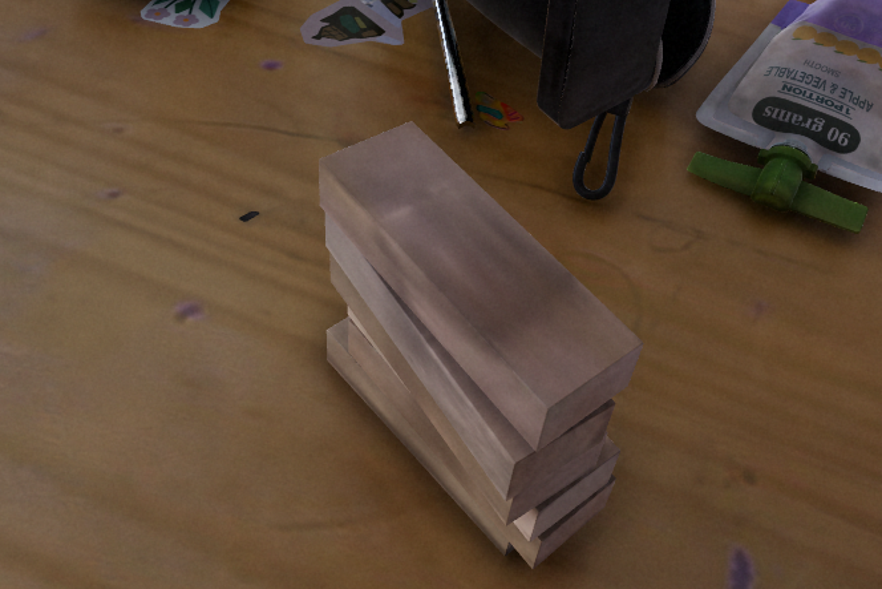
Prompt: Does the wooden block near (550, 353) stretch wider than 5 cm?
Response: no

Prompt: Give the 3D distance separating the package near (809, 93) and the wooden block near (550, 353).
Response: 22.8 cm

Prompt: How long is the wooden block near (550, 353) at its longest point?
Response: 7.6 cm

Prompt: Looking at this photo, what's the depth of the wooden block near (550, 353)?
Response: 16.3 cm

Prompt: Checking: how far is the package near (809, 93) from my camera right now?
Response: 35.4 cm

